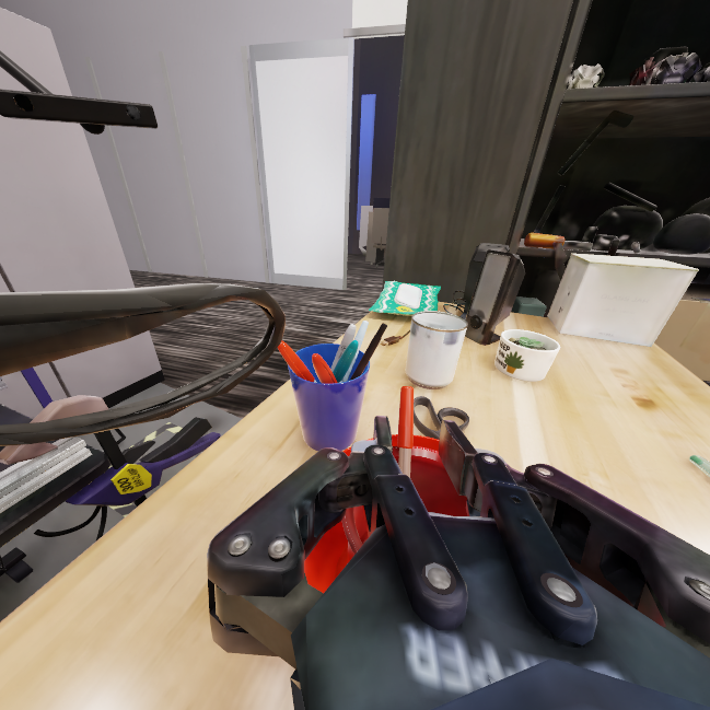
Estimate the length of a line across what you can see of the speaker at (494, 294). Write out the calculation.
Physical size: about 17.0 cm
Opposite edges: (479, 344), (508, 252)
Size in the image = sqrt((508 - 479)^2 + (344 - 252)^2) = 96 px
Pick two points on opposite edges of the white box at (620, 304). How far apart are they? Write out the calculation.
Physical size: about 17.0 cm
Opposite edges: (615, 341), (628, 257)
Size in the image = sqrt((628 - 615)^2 + (341 - 257)^2) = 85 px
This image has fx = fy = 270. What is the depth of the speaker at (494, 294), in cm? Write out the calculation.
Distance = focal length * physical size / size in the image = 270 * 17.0 / 96 = 47.8 cm
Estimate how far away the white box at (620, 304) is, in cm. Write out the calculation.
Distance = focal length * physical size / size in the image = 270 * 17.0 / 85 = 54.0 cm
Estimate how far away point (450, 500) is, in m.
0.19
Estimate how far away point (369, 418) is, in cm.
34.2
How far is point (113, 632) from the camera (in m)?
0.17
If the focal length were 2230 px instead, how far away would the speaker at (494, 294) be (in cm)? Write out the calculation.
Distance = focal length * physical size / size in the image = 2230 * 17.0 / 96 = 394.9 cm
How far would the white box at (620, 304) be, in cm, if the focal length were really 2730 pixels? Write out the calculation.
Distance = focal length * physical size / size in the image = 2730 * 17.0 / 85 = 546.0 cm
